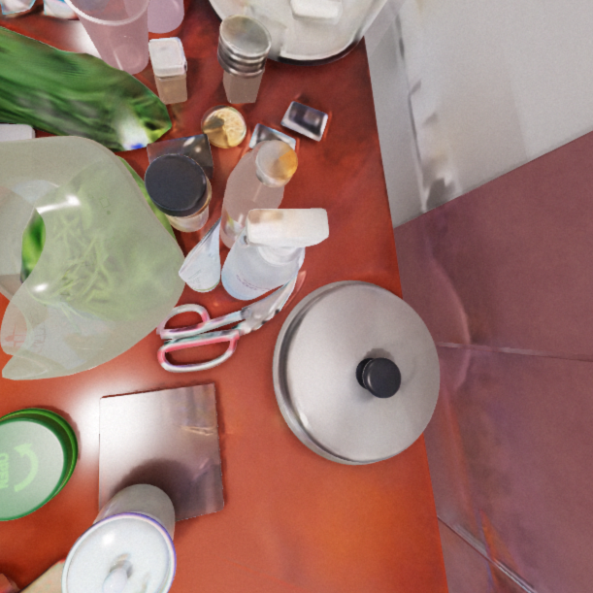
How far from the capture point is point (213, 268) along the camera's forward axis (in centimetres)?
31.8

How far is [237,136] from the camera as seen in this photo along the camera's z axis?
0.440 metres

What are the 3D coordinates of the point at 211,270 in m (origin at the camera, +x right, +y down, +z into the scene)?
(-0.088, -0.027, 0.316)

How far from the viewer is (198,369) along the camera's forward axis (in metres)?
0.402

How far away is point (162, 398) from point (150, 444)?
2.11 inches

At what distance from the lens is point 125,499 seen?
0.341m

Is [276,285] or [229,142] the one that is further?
[229,142]

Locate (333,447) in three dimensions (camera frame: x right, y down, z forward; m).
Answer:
(0.044, 0.191, 0.429)

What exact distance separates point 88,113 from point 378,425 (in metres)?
0.550

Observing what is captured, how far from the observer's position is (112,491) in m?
0.370

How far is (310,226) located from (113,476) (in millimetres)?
373

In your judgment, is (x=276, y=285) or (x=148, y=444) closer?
(x=276, y=285)

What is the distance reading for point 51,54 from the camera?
0.371 metres

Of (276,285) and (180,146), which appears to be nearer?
(276,285)

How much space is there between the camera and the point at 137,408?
382 millimetres

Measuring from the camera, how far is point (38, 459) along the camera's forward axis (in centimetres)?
33.5

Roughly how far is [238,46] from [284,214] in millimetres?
286
